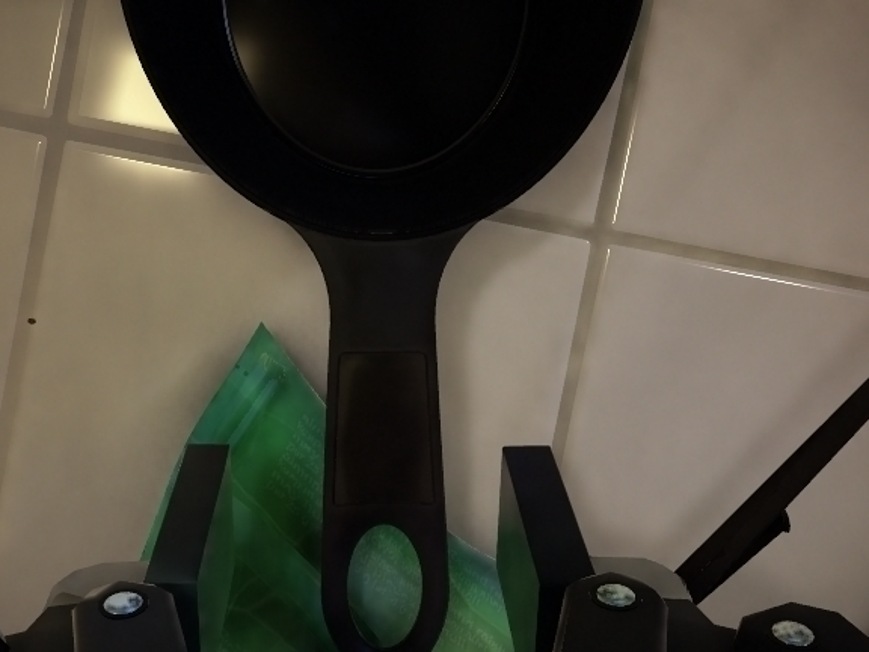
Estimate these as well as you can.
What is the lateral distance, with direction, from the gripper tips to the point at (299, 156)? -> left by 1.2 centimeters
If you want to line up with the point at (50, 0), is it a left or a right move? -> left
In the hand cam, gripper up or down to aim squarely at the point at (299, 156)? -> up
Need the vertical delta between the gripper's pointing axis and the point at (50, 0) in end-effector coordinates. -> up by 6.8 centimeters
